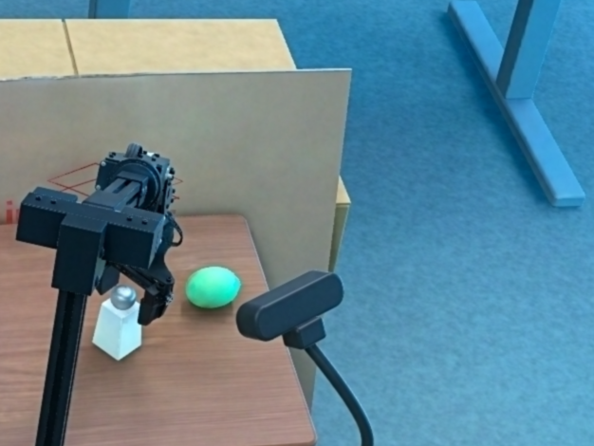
Query: Find the distance between the white shaker seen at <126, 332> and the camera. Report lengths in cm.
Result: 168
Query: Which is nearer to us in this shot, the spot at <534, 340> or the spot at <467, 46>?
Result: spot at <534, 340>
Query: how far apart the spot at <147, 116> and the white shaker seen at <126, 332>
Report lengths in cm.
Result: 27
Query: Let me know the depth of the spot at <489, 290>. Report lengths in cm.
Result: 295
Query: What is the depth value of the spot at <444, 177>, in cm?
Result: 318
Query: Who is nearer to the camera, the spot at <435, 298> or the spot at <120, 364>?
Result: spot at <120, 364>
